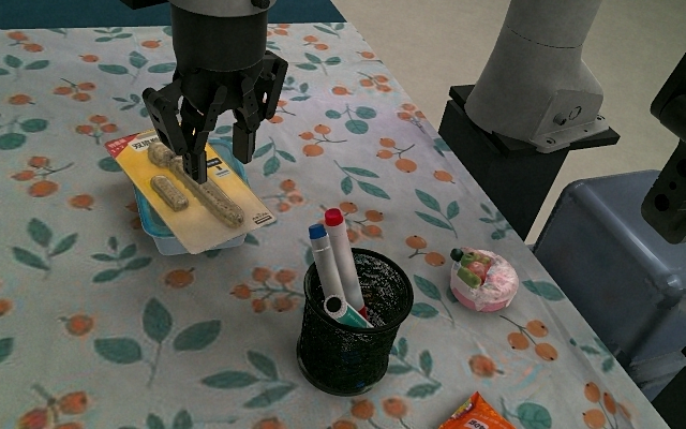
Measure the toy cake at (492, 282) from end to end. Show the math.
Physical size ≈ 6.7 cm
Edge pixels: (451, 274), (517, 288)
Size in the image = sqrt((517 - 451)^2 + (288 - 274)^2) = 67 px
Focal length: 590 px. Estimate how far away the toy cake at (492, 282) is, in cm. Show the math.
Depth = focal length * physical size / size in the image = 590 * 6.7 / 67 = 59.0 cm
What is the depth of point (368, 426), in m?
0.498
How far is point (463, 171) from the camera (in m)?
0.790
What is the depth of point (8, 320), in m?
0.522
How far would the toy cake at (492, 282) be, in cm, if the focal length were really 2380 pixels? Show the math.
Depth = focal length * physical size / size in the image = 2380 * 6.7 / 67 = 238.0 cm
